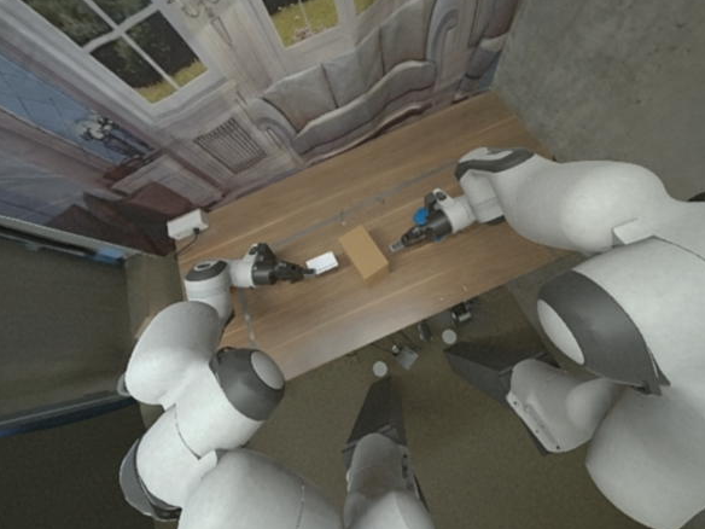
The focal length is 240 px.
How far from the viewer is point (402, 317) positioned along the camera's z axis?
2.588ft

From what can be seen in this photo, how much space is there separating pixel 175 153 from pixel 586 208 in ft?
3.193

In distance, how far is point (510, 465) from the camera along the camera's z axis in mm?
1322

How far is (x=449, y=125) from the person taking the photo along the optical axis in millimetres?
956

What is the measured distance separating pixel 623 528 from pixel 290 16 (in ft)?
8.163

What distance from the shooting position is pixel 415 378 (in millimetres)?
1512

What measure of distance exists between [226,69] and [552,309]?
2.707 ft

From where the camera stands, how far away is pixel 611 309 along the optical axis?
0.190 meters

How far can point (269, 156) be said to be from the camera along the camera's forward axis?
0.893m

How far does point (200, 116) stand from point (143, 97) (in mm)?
118

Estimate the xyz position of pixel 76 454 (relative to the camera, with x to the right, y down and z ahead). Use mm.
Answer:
(-1437, 993, 1380)

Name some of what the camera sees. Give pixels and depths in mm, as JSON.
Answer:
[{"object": "white power strip box", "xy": [198, 219], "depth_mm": 970}, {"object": "brown cardboard package", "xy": [360, 254], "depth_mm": 708}]

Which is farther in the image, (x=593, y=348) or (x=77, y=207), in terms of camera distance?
(x=77, y=207)

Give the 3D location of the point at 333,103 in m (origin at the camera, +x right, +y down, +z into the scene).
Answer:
(-0.057, -0.527, 0.767)

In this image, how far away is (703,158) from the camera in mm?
507

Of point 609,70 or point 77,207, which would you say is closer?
point 609,70

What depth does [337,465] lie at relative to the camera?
57.75 inches
